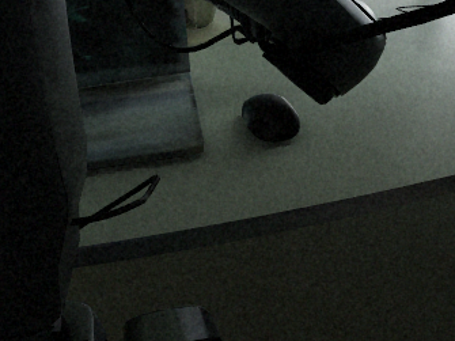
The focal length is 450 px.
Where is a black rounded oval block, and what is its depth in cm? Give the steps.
Position in the image: (279, 122)
Edge pixels: (253, 134), (286, 102)
Apparent size = √((286 - 253)² + (134 - 102)²) = 46 px
Real size ≈ 5.7 cm
Distance from the camera = focal length · real size / apparent size = 450 · 5.7 / 46 = 55.8 cm
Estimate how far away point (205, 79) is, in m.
0.72
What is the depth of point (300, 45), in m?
0.26
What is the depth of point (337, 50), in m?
0.27
